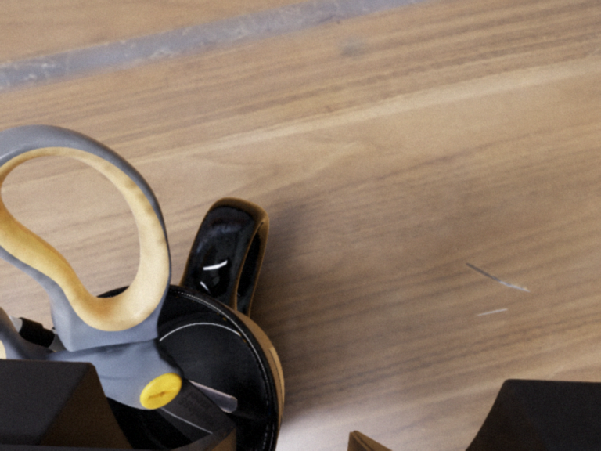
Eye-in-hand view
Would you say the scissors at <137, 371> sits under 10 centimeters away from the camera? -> No.
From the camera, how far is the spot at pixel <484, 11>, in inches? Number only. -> 12.8
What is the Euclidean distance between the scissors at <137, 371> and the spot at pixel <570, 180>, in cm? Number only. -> 27.3
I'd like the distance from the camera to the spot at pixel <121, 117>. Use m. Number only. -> 0.304
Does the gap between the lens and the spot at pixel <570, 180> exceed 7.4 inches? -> Yes.
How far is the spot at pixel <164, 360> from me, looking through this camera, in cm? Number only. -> 17.2
